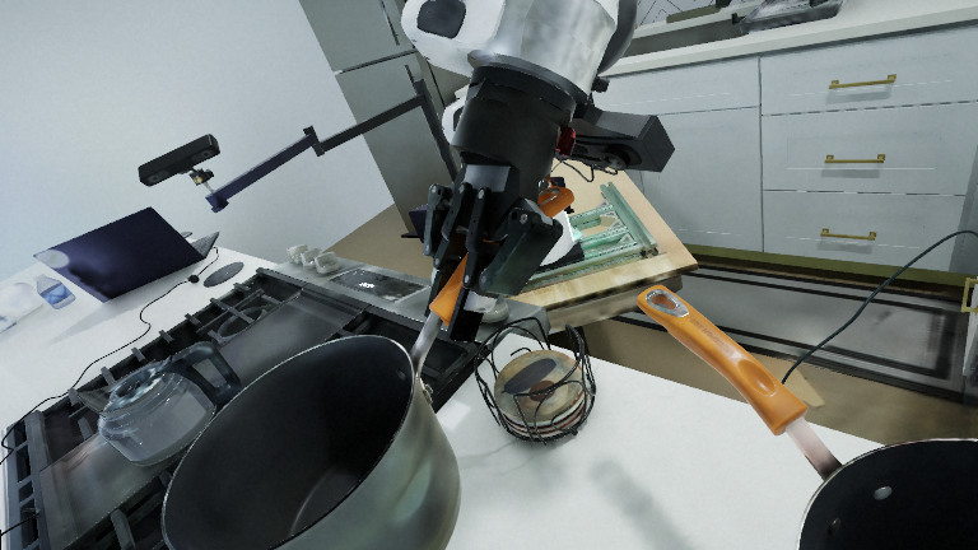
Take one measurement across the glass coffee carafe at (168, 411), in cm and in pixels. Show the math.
Actual size ≈ 13.3 cm
Edge pixels: (149, 364), (183, 448)
Size in the image = sqrt((183 - 149)^2 + (448 - 364)^2) = 91 px
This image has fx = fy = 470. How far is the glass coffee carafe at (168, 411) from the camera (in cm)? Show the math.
Depth = focal length * actual size / size in the image = 470 * 13.3 / 91 = 68.7 cm
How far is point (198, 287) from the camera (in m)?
1.24
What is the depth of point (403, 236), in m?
1.44
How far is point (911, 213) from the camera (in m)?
1.45
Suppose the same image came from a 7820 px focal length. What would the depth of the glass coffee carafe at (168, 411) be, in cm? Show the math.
Depth = focal length * actual size / size in the image = 7820 * 13.3 / 91 = 1142.9 cm
